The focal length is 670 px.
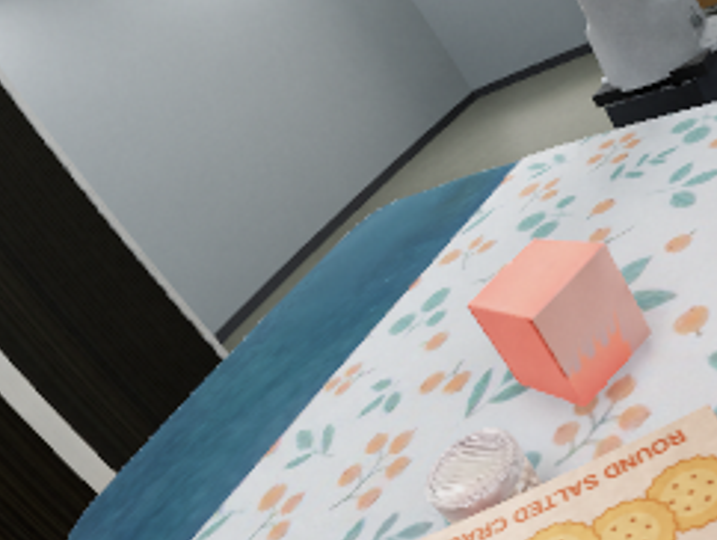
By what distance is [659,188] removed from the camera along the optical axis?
54.1 cm

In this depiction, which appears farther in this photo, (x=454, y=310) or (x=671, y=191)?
(x=454, y=310)

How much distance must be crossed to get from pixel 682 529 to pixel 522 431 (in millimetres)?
191

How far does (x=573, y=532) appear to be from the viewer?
0.758 feet

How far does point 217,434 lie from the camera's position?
27.82 inches

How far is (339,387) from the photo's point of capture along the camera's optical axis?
1.994ft

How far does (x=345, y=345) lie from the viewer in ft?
2.262

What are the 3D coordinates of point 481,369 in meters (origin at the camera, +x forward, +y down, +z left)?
(0.479, 0.072, -0.090)

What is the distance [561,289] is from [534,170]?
1.474 ft

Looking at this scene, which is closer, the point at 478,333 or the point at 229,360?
the point at 478,333

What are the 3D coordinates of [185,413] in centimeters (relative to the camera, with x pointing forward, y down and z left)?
(84.1, 18.4, 22.9)

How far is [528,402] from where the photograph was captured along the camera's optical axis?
16.13 inches

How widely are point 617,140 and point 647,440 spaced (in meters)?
0.521

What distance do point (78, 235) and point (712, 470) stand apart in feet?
4.836

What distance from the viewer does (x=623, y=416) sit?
0.341 meters

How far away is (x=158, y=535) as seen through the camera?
58.7 centimetres

